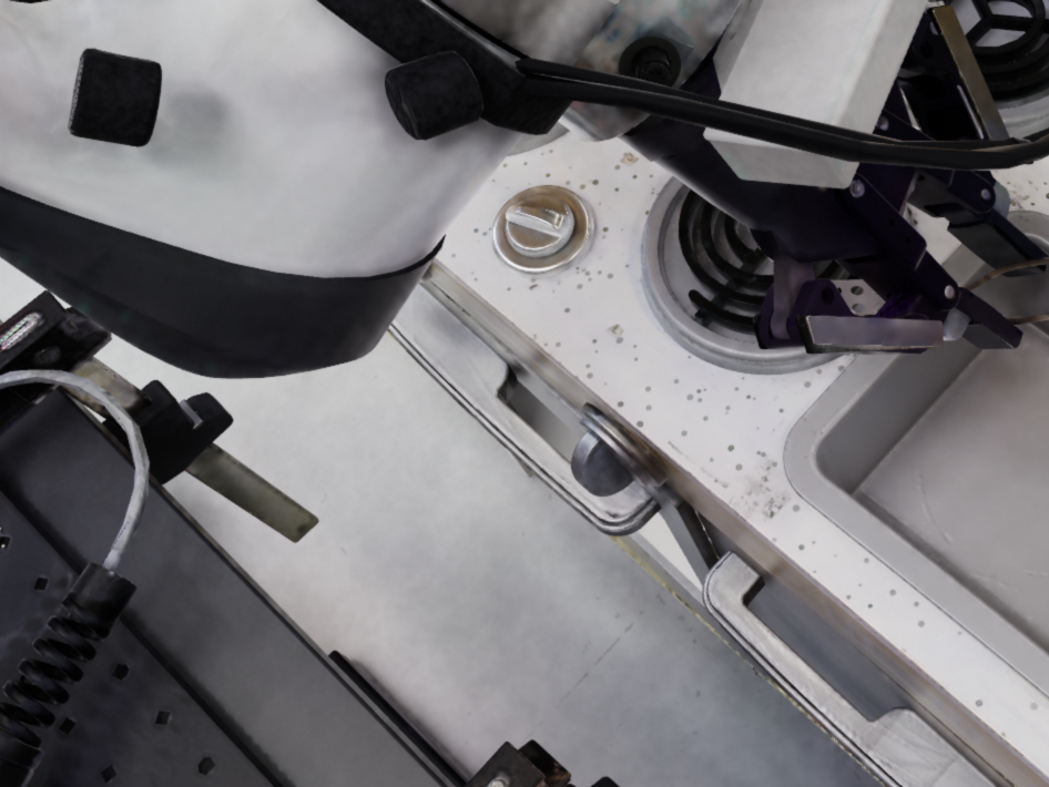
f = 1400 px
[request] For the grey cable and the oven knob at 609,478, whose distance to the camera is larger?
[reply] the oven knob
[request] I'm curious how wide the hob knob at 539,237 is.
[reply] approximately 3.5 cm
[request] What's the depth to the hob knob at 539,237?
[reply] approximately 71.3 cm
